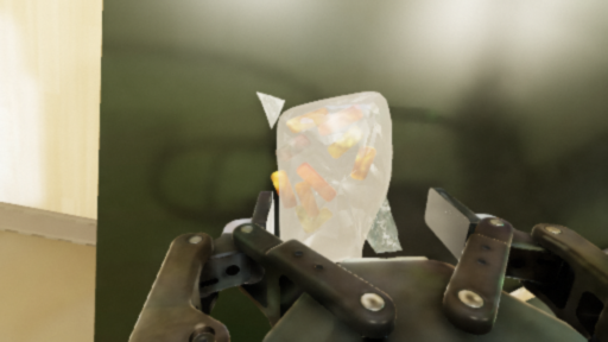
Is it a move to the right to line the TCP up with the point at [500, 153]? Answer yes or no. yes
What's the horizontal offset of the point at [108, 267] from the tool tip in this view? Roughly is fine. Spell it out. left: seven inches
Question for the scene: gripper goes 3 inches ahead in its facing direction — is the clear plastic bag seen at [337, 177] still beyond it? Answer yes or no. no
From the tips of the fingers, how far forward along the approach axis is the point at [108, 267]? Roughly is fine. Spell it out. two inches
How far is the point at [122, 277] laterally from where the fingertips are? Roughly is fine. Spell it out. left: seven inches
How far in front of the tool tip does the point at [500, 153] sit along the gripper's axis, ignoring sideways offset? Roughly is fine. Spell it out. two inches
